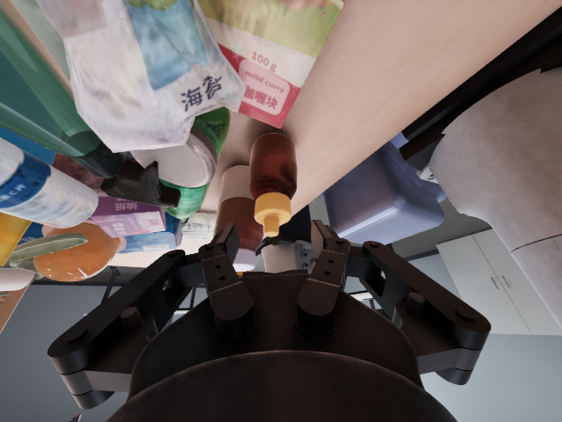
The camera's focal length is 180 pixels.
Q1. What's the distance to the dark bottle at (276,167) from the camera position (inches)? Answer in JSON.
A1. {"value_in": 7.9}

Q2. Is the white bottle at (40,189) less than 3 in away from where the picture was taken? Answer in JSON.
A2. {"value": false}

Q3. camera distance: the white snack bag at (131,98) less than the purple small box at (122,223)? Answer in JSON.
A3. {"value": true}

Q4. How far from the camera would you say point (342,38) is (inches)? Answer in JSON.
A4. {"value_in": 6.1}

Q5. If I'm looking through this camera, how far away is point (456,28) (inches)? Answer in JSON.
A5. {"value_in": 6.1}

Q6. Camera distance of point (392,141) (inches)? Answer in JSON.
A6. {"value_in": 16.8}

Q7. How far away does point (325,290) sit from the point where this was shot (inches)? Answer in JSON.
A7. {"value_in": 2.5}

